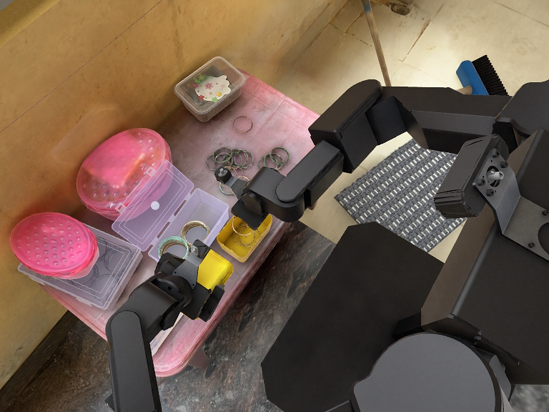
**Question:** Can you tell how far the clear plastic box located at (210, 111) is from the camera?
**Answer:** 1125 mm

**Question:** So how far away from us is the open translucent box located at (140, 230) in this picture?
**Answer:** 925 mm

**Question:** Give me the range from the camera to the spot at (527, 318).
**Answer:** 386 mm

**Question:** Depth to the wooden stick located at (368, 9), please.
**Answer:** 1376 mm

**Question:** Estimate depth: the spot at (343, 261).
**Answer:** 1225 mm

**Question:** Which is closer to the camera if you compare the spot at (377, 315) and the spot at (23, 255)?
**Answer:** the spot at (23, 255)

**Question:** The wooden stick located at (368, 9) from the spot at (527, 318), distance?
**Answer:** 1256 mm

